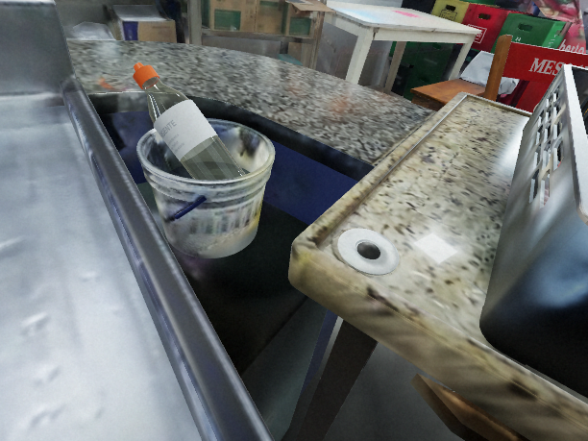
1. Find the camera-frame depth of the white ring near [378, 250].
Roughly 263 millimeters.
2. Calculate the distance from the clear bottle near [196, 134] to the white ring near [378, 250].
Roughly 255 millimeters.
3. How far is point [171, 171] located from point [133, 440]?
Roughly 366 millimeters.
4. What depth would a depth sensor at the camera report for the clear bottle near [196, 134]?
Roughly 388 millimeters.
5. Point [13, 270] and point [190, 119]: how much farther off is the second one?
Roughly 170 millimeters.
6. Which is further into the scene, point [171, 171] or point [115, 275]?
Point [171, 171].
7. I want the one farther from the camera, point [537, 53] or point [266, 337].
Point [537, 53].
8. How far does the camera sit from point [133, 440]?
Roughly 156 millimeters.
